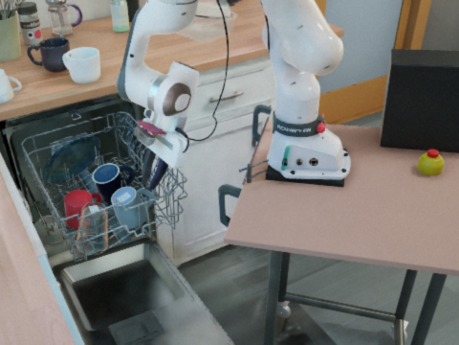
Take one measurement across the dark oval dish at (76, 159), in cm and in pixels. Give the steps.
True span ≈ 20.6 cm
Endpoints: (44, 180), (98, 139)
Span in pixels = √((98 - 44)² + (180 - 139)²) = 68 px
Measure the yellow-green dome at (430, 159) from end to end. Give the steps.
True span ≈ 6.9 cm
Endpoints: (430, 149), (430, 176)
Span in pixels = 176 - 149 = 27 px
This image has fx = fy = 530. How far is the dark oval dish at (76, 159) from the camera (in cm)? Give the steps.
Distance = focal length × true span / span in pixels = 530 × 20.6 / 68 = 160.6 cm
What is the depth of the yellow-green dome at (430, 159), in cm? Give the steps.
Distance = focal length × true span / span in pixels = 530 × 6.9 / 27 = 135.4 cm
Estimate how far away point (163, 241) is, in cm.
205.5
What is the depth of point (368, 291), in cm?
208.9
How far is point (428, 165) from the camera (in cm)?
135.7
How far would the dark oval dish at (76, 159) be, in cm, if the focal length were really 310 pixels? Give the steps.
Distance = focal length × true span / span in pixels = 310 × 20.6 / 68 = 93.9 cm
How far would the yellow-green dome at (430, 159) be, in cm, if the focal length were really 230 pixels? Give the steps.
Distance = focal length × true span / span in pixels = 230 × 6.9 / 27 = 58.8 cm
